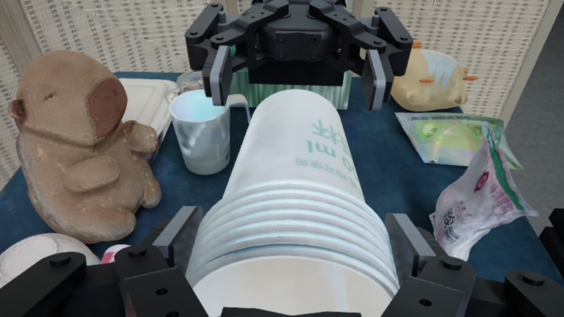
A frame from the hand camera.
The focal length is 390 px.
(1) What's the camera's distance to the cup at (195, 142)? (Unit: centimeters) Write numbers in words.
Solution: Fifty-one centimetres
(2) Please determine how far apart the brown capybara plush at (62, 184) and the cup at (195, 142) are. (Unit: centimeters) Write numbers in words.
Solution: Seventeen centimetres
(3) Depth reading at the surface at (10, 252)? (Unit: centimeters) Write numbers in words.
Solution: Thirty-nine centimetres
